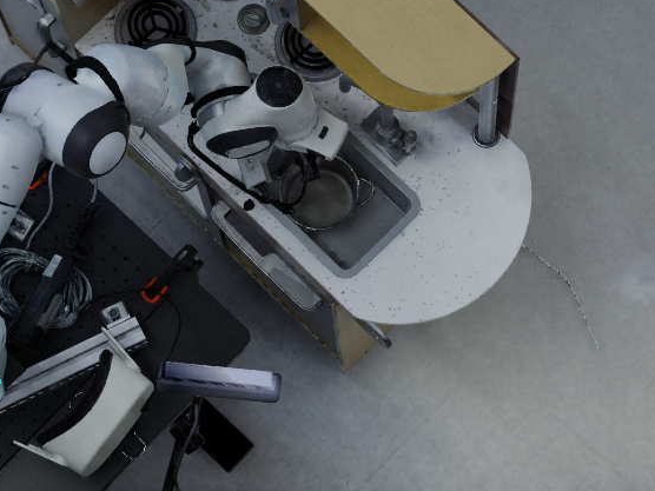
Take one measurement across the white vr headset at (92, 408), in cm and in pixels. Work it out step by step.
True size ≈ 19.2 cm
Edges: (52, 461), (131, 358)
Size in pixels = √((131 − 52)² + (461 − 358)²) = 130 px
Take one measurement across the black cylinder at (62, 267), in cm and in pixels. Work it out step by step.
True size ≈ 25.4 cm
Edges: (20, 348), (96, 204)
Size in pixels = √((96 − 20)² + (348 − 204)²) = 163 px
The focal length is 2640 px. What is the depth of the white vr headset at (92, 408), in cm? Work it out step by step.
Depth = focal length × true size / size in pixels = 2640 × 19.2 / 130 = 389.9 cm
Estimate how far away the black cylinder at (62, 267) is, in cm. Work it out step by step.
Depth = focal length × true size / size in pixels = 2640 × 25.4 / 163 = 411.4 cm
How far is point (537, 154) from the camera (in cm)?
486.7
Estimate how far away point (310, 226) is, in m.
4.32
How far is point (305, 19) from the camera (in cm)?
406.1
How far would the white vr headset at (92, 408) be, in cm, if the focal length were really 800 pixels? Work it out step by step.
Depth = focal length × true size / size in pixels = 800 × 19.2 / 130 = 118.2 cm
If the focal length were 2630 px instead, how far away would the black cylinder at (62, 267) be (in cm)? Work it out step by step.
Depth = focal length × true size / size in pixels = 2630 × 25.4 / 163 = 409.8 cm
